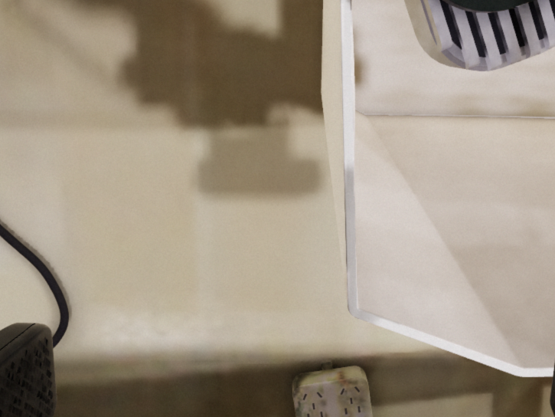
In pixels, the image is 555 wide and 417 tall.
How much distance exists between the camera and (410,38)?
67.2 cm

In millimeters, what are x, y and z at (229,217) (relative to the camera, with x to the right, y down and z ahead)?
(-44, 8, 721)

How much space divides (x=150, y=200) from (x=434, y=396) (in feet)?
1.108

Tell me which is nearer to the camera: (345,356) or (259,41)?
(259,41)

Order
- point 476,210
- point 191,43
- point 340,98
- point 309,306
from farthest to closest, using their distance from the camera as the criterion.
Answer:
point 309,306
point 191,43
point 476,210
point 340,98

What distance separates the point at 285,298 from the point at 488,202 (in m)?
0.342

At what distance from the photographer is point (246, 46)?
2.240ft

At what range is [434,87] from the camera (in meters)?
0.682

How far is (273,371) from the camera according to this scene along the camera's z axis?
29.91 inches

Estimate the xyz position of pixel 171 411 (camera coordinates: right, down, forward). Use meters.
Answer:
(-0.103, 0.199, 0.769)

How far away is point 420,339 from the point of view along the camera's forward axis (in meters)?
0.247

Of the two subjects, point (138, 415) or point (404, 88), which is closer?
point (404, 88)

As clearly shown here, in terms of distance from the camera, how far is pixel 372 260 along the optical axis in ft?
0.974

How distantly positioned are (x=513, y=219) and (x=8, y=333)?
308 mm

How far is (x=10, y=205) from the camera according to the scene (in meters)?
0.716

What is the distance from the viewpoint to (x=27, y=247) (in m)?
0.726

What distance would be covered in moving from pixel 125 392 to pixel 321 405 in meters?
0.190

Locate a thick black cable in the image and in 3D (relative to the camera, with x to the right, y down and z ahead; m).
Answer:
(3,231), at (-0.245, 0.021, 0.708)
